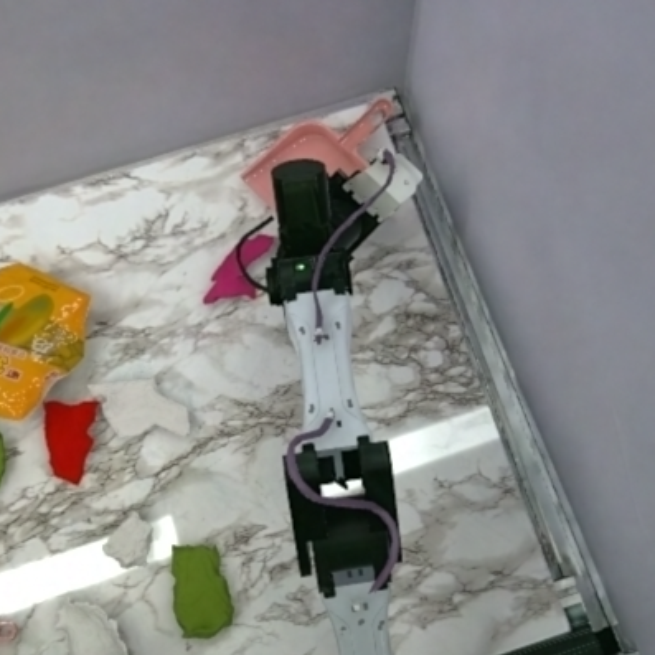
less depth (the point at [370, 609] vs the point at [409, 212]):
point at [370, 609]
the red scrap at [61, 446] to the point at [266, 113] dist (cm):
50
distance from camera to the point at [55, 177] (cm):
120
